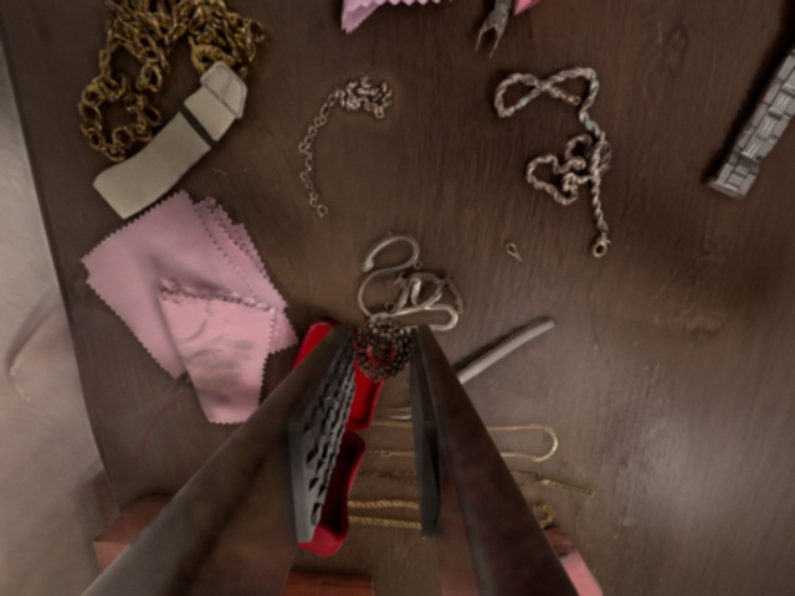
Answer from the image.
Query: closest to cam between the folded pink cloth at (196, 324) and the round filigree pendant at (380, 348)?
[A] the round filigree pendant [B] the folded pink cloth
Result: [A] the round filigree pendant
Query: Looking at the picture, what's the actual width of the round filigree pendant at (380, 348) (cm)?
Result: 1.9 centimetres.
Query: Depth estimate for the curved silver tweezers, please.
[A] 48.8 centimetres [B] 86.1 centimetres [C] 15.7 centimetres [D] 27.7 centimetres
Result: [C] 15.7 centimetres
